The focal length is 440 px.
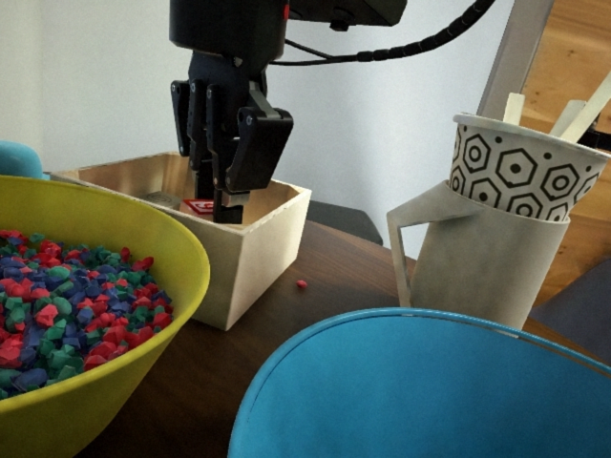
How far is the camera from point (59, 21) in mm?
1422

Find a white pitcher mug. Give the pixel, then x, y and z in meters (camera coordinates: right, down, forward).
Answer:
[503, 249], at (0.114, 0.012, 0.253)

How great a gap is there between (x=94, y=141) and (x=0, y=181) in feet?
4.895

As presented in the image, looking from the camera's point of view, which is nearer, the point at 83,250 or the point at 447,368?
the point at 447,368

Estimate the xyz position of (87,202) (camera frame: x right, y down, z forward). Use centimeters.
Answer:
(-11.9, -1.4, 23.9)

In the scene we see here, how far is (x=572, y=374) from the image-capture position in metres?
0.183

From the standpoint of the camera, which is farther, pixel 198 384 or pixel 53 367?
pixel 198 384

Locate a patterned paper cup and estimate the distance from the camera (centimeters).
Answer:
(502, 169), 24.5 centimeters

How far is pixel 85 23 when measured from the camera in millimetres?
1431

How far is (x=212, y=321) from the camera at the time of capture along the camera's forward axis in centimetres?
25.9

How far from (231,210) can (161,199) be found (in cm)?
6.7

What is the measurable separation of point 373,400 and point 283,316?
11.8cm

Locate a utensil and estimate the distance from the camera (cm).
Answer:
[575,108], 29.1 cm

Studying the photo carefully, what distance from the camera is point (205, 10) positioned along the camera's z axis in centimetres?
25.2

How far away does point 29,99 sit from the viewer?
4.627 ft

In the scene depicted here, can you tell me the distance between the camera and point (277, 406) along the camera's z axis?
0.448ft

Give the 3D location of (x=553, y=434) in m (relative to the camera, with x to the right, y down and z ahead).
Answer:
(0.102, 0.085, 0.181)

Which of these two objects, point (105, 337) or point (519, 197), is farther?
point (519, 197)

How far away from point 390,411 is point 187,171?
0.275 m

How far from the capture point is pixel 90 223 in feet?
0.782
